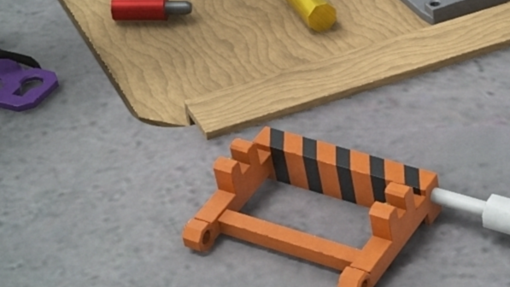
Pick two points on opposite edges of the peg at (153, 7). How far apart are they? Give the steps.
Real size: about 4.5 cm
Edge pixels: (111, 7), (192, 7)
Apparent size = 192 - 111 = 81 px
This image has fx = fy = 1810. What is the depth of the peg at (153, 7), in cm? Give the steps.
Distance from the camera = focal length * real size / apparent size = 1810 * 4.5 / 81 = 100.6 cm
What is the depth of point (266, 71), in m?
0.952
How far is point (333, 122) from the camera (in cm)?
89.3
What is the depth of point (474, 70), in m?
0.922
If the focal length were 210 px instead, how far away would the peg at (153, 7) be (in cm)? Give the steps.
Distance from the camera = focal length * real size / apparent size = 210 * 4.5 / 81 = 11.7 cm
